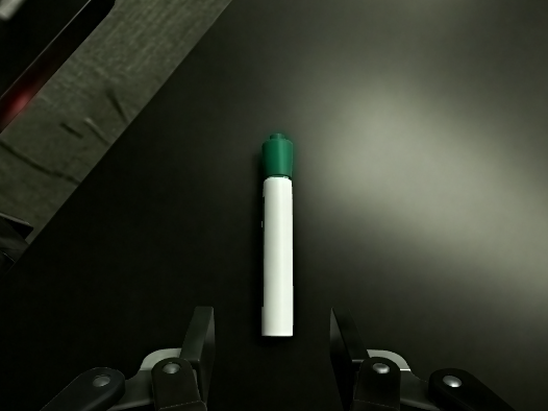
gripper advance to level with the green-capped white marker at pixel (278, 269) = 2.8in.
point (234, 380) left-right relation to gripper = Left.
point (234, 380) up/down offset (gripper frame) = Down: 2.6in.
sideways offset of the green-capped white marker at pixel (278, 269) from fingertips = Right: 0.2in.
point (234, 380) ahead of fingertips along the gripper's pointing direction = 2.3in.
